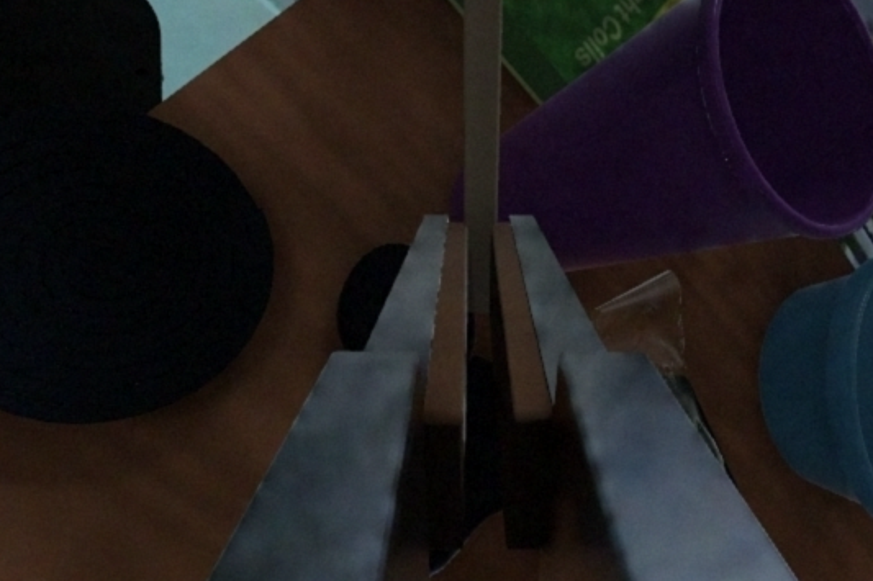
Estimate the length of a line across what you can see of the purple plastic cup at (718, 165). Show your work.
Real size ≈ 7.9 cm
Edges: (622, 44), (777, 238)
Size in pixels = sqrt((777 - 622)^2 + (238 - 44)^2) = 248 px
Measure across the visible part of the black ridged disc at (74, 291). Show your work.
Real size ≈ 11.7 cm
Edges: (74, 104), (74, 423)
Size in pixels = 423 - 104 = 319 px
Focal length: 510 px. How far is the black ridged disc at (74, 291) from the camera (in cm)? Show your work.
Depth = focal length * real size / size in pixels = 510 * 11.7 / 319 = 18.7 cm
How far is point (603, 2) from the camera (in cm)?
31.2
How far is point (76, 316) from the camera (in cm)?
18.2
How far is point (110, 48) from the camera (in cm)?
58.9
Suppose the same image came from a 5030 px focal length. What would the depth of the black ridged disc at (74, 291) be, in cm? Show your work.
Depth = focal length * real size / size in pixels = 5030 * 11.7 / 319 = 184.5 cm
